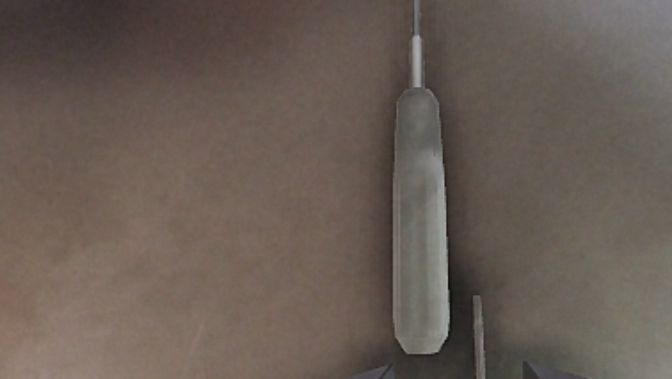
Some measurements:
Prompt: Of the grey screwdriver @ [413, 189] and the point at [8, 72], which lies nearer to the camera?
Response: grey screwdriver @ [413, 189]

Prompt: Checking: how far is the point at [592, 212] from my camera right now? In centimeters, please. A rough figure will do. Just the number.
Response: 13

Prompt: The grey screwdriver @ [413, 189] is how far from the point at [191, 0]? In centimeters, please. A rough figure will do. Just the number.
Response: 8

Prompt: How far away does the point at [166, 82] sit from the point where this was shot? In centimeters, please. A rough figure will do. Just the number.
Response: 16

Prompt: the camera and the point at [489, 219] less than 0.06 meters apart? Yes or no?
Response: No

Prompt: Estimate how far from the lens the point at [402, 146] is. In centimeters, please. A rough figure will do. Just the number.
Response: 13

